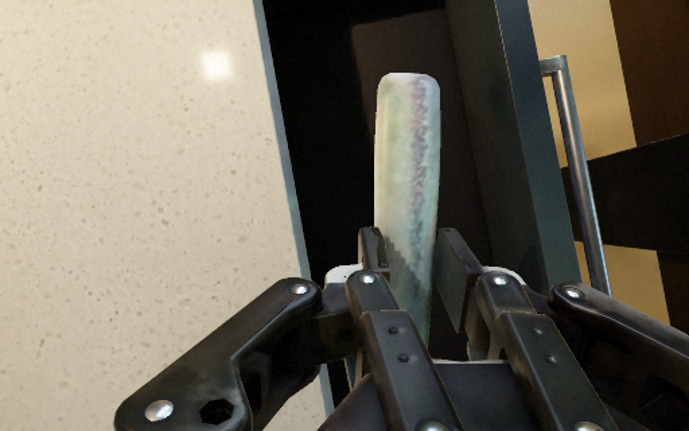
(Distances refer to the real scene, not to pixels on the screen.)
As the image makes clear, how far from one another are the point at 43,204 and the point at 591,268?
38.0 centimetres

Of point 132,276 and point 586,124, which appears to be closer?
point 132,276

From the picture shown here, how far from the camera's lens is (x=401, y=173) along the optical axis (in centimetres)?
17.2

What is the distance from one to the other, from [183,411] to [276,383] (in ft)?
0.14

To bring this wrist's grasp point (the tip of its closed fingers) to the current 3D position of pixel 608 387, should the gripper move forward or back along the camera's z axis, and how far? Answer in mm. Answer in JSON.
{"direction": "back", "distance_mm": 52}

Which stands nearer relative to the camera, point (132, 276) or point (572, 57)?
point (132, 276)

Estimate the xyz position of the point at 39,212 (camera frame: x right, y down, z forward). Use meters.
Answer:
(-0.192, -0.002, 0.284)

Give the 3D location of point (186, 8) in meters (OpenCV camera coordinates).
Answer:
(-0.098, -0.128, 0.281)

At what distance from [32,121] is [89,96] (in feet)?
0.13

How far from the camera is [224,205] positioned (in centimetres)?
27.7

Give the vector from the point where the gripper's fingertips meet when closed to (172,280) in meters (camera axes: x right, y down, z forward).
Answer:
(-0.129, 0.027, 0.106)

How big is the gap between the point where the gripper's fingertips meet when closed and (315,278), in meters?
0.30

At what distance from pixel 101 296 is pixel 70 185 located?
7.3 centimetres

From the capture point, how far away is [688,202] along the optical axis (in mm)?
368

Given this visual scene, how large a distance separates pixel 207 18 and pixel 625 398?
11.13 inches

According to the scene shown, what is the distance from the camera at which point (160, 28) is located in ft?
0.92

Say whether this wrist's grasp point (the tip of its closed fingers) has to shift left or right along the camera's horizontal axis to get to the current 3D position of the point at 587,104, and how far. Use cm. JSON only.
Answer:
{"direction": "right", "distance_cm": 58.8}

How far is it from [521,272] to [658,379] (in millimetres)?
268

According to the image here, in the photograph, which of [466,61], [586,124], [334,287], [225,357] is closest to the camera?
[225,357]

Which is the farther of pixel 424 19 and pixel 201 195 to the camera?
pixel 424 19

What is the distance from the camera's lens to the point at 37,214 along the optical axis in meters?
0.28

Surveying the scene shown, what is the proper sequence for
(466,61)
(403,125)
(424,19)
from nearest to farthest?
(403,125) < (466,61) < (424,19)

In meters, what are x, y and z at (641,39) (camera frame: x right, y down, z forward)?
(0.274, -0.162, 0.417)

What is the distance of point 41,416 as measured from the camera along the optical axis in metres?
0.28

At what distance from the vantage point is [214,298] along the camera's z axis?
0.905 feet

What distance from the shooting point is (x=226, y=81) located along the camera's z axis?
0.28m

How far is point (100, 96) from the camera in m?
0.28
